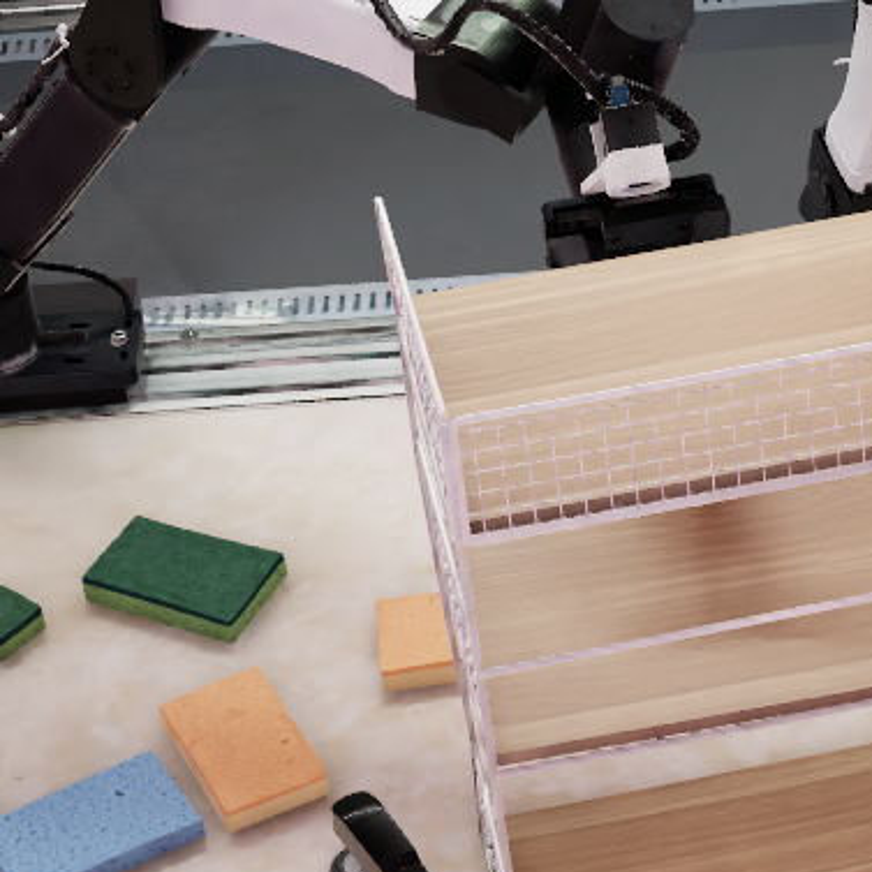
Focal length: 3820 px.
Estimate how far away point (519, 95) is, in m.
2.236
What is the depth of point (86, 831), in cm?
230.3
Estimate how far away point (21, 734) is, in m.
2.394
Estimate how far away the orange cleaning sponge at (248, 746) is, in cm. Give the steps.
Physical size ≈ 7.0 cm
Edge pixels: (196, 779), (293, 719)
Size in pixels = √((293 − 196)² + (779 − 719)²) = 114 px
Distance from the camera = focal length × physical size / size in pixels = 3820 × 7.0 / 114 = 234.6 cm
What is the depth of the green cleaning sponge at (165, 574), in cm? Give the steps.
Physical size ≈ 11.7 cm
Edge pixels: (99, 557), (268, 601)
Size in pixels = √((268 − 99)² + (601 − 557)²) = 175 px
Distance from the camera = focal length × physical size / size in pixels = 3820 × 11.7 / 175 = 255.4 cm
